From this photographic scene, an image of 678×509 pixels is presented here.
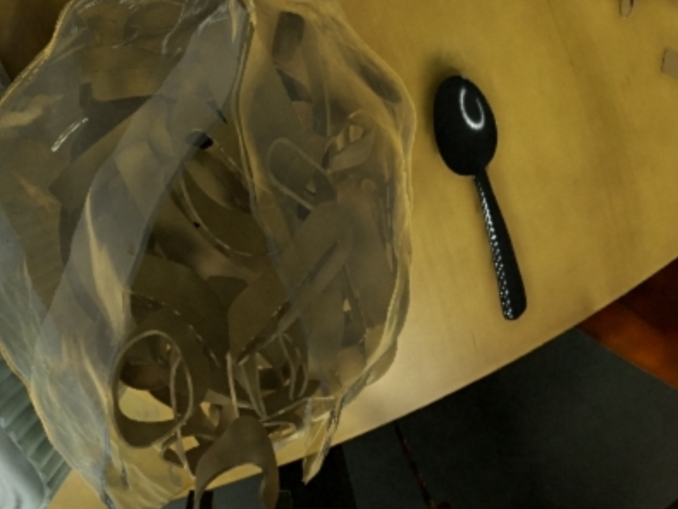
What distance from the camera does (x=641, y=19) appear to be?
0.964ft

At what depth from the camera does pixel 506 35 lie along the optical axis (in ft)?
0.927

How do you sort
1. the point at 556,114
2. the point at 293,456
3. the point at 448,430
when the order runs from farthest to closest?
the point at 448,430
the point at 293,456
the point at 556,114

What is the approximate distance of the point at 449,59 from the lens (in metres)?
0.281

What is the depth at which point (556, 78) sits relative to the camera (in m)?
0.293

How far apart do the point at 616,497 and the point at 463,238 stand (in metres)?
1.587

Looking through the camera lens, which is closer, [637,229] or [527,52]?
[527,52]

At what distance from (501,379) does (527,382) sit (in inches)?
3.11

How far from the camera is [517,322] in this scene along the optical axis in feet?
1.069

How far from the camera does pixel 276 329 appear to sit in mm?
134

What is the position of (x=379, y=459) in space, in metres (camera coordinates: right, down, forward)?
(0.110, 0.503, 1.189)

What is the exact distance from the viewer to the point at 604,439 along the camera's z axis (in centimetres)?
130.2

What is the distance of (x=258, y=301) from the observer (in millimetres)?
133

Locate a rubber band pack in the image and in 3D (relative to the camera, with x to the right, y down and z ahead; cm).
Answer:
(293, 176), at (-0.8, -1.4, 9.1)

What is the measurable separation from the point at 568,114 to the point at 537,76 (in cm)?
3.3

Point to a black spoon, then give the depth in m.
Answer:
[455, 117], 0.285 m

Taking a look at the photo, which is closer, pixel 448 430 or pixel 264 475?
pixel 264 475

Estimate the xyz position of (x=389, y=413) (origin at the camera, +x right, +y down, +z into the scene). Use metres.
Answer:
(0.035, 0.105, 0.327)

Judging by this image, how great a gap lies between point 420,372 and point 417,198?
4.39 inches
